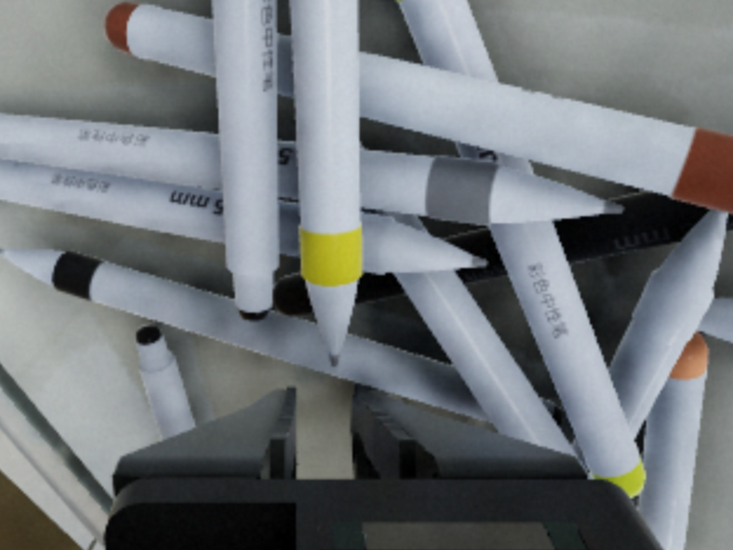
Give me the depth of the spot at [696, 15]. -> 4.9 in
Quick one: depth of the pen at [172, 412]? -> 7.6 in
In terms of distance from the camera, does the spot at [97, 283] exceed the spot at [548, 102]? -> yes
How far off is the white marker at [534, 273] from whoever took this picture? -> 5.3 in
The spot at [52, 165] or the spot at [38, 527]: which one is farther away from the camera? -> the spot at [38, 527]
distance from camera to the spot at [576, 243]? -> 5.5 in
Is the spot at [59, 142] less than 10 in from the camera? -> yes
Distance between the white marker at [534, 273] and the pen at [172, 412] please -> 4.1 in
